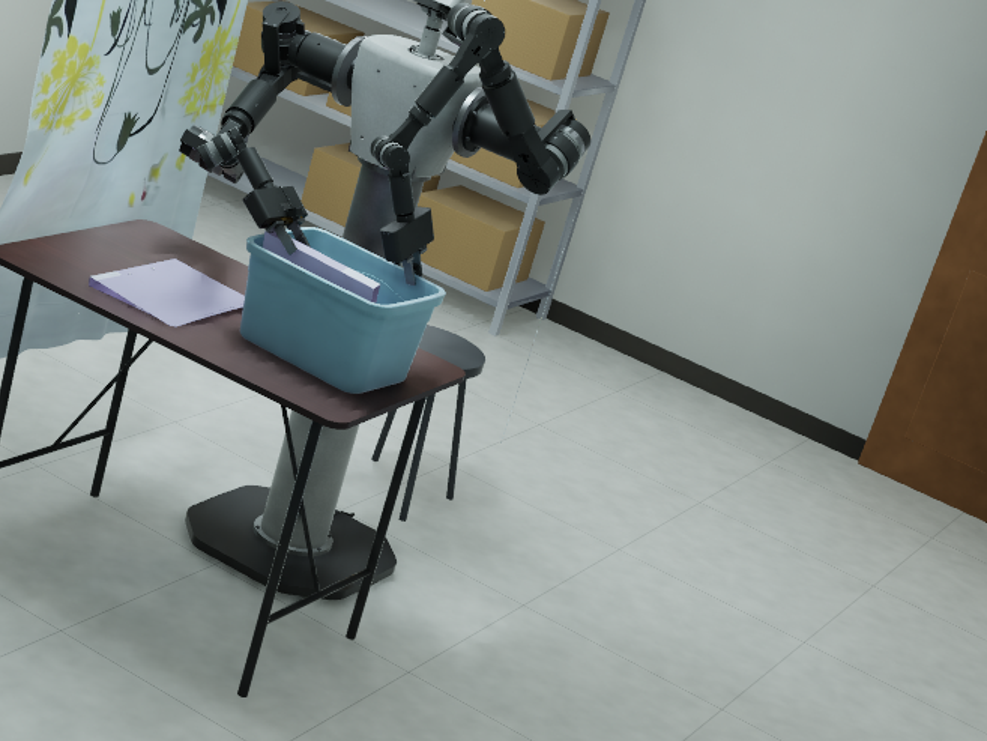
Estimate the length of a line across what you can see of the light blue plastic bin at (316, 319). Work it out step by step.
Physical size ≈ 41.3 cm
Opposite edges: (248, 268), (416, 350)
Size in the image = √((416 − 248)² + (350 − 268)²) = 187 px
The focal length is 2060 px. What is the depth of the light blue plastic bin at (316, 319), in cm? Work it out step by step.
Distance from the camera = focal length × physical size / size in the image = 2060 × 41.3 / 187 = 455.0 cm
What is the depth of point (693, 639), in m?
5.578
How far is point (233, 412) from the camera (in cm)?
615.0
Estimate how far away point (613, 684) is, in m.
5.215
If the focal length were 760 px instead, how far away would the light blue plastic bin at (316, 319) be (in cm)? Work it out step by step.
Distance from the camera = focal length × physical size / size in the image = 760 × 41.3 / 187 = 167.9 cm
